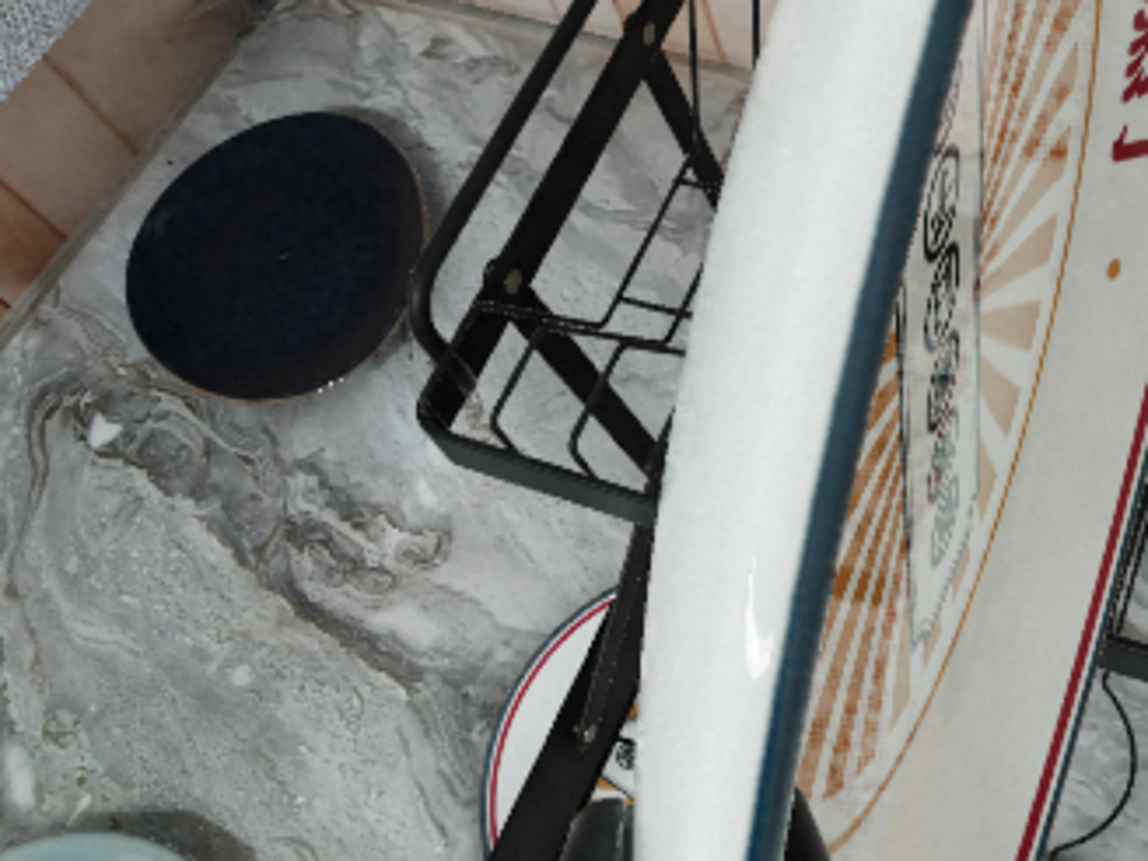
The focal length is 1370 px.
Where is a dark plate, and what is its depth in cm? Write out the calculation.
Position in the image: (292, 232)
Edges: (168, 374), (395, 147)
Size in pixels = √((395 − 168)² + (374 − 147)²) = 321 px
Real size ≈ 16.8 cm
Depth = focal length × real size ÷ size in pixels = 1370 × 16.8 ÷ 321 = 71.7 cm
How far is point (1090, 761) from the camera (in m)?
0.518
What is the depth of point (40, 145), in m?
0.835
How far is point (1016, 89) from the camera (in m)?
0.164
